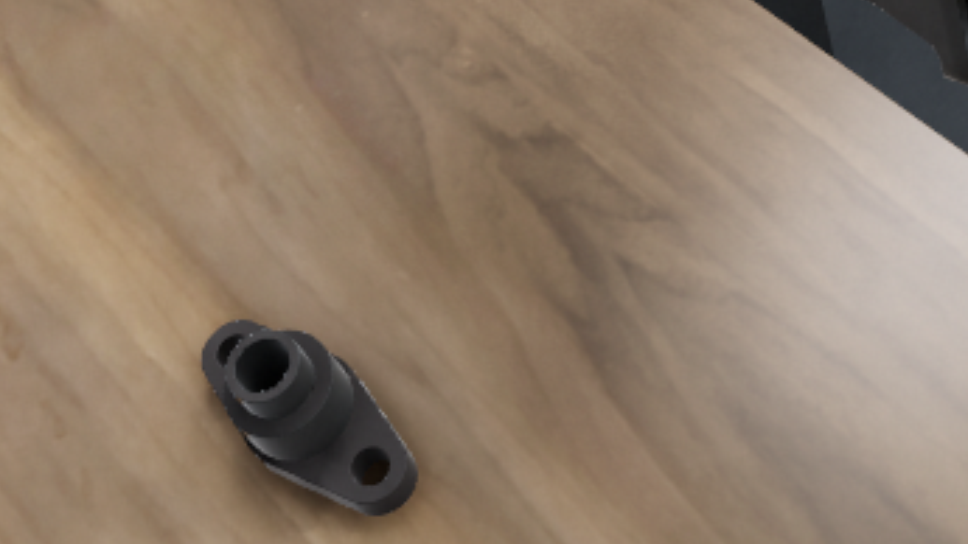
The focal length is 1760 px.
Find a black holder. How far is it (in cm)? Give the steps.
Position in the image: (284, 408)
Opposite edges: (255, 454), (361, 381)
Size in pixels = sqrt((361 - 255)^2 + (454 - 381)^2) = 129 px
True size ≈ 4.9 cm
Distance = focal length * true size / size in pixels = 1760 * 4.9 / 129 = 66.9 cm
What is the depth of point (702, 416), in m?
0.619
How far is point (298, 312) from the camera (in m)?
0.704
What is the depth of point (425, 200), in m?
0.708
